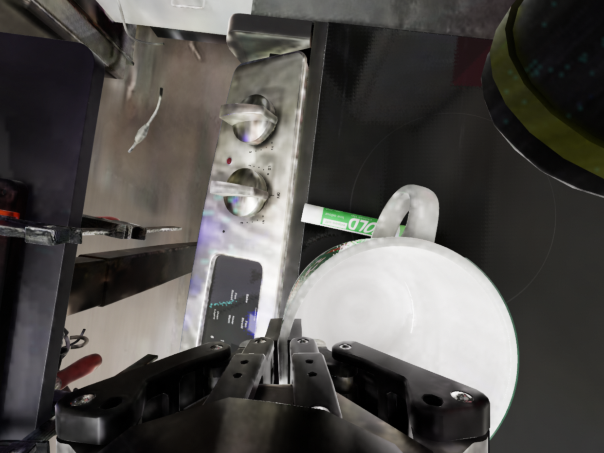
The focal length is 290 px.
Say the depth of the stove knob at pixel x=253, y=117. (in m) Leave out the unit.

0.283

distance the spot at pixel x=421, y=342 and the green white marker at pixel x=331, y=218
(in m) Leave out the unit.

0.126

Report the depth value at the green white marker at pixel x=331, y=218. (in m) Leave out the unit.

0.272

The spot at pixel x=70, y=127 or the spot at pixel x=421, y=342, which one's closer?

spot at pixel x=421, y=342

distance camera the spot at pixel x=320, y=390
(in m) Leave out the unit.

0.081

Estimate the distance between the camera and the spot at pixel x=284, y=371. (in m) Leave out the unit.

0.140

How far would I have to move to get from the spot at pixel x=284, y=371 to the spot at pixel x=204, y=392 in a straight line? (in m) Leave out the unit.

0.038

